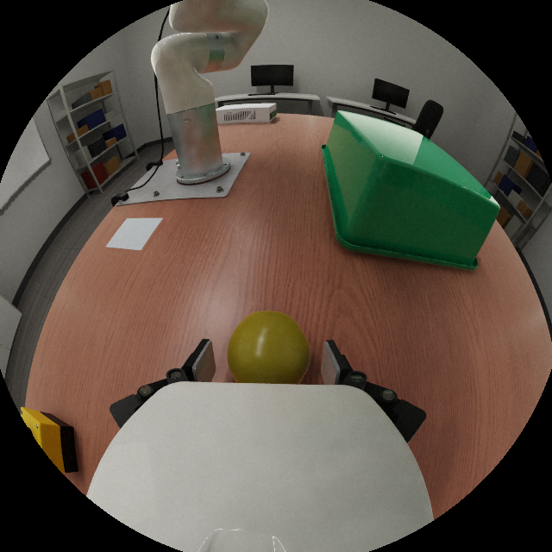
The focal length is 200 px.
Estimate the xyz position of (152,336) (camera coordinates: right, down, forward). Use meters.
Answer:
(-0.138, 0.068, 0.187)

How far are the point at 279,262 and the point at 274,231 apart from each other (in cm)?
5.6

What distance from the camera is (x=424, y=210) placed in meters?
0.196

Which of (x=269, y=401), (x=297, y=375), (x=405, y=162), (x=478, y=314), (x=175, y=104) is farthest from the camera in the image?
(x=175, y=104)

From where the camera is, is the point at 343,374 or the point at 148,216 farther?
the point at 148,216

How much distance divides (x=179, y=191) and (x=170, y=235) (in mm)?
127

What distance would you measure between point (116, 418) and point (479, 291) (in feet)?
1.514

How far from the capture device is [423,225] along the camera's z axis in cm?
21.2

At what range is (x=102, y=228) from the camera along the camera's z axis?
0.992 ft

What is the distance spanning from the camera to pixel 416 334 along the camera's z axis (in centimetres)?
18.8

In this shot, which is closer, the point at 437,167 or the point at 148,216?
the point at 437,167

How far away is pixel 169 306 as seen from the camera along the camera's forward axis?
0.209 meters

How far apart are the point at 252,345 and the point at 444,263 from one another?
1.002 ft

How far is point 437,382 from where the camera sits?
0.152 meters

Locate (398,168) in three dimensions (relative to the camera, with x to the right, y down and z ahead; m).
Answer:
(0.134, -0.117, 0.169)

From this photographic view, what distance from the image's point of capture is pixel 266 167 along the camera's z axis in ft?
1.301

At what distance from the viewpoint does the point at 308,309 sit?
0.210 m

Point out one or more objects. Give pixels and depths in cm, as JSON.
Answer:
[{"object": "green plastic box", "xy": [397, 190], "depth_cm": 18.8}, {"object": "yellow green pear", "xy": [256, 358], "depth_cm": 12.1}, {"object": "control box", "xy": [267, 109], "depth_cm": 61.8}]
